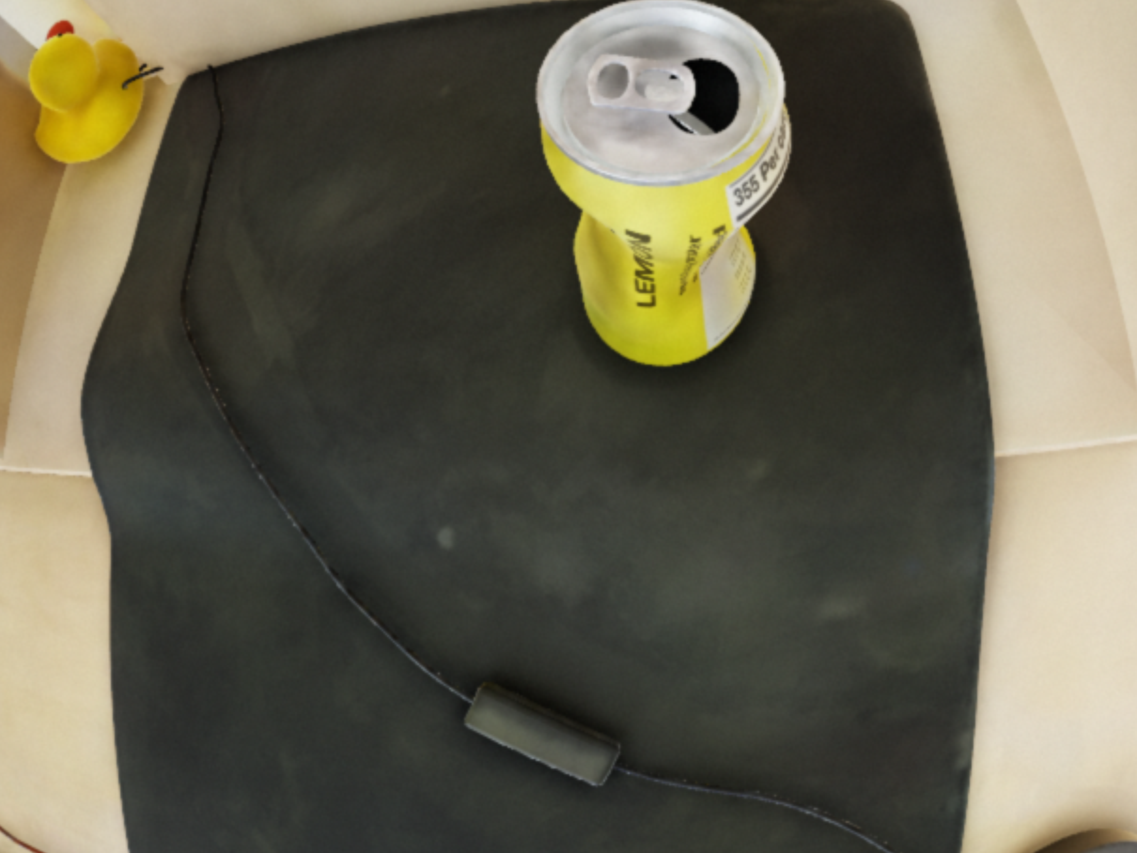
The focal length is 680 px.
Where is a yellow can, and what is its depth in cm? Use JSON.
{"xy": [686, 177], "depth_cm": 12.9}
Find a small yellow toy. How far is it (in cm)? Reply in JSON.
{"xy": [93, 96], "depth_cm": 28.7}
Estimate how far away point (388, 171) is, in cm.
28.4
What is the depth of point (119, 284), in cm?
28.4
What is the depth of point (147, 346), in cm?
26.2
